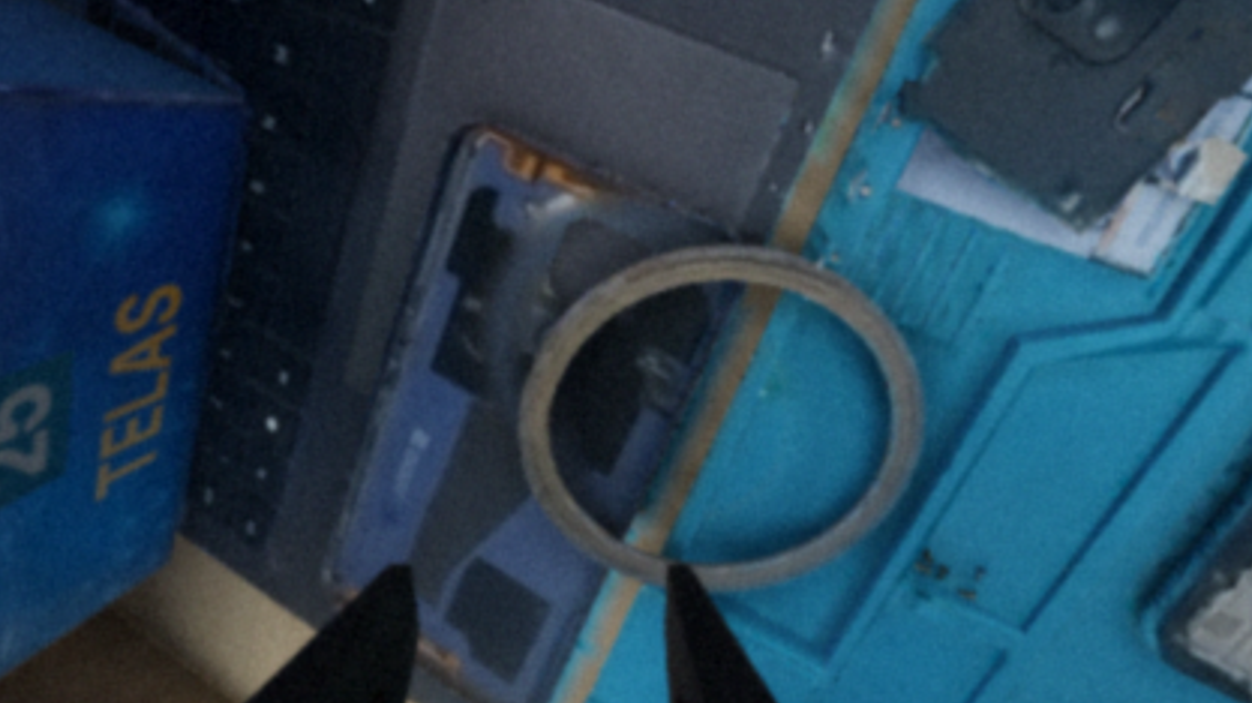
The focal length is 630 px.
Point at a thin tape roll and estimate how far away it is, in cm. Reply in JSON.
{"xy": [592, 542], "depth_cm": 15.1}
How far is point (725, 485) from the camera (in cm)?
16.3
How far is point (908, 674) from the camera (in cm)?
15.6
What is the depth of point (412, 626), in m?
0.092
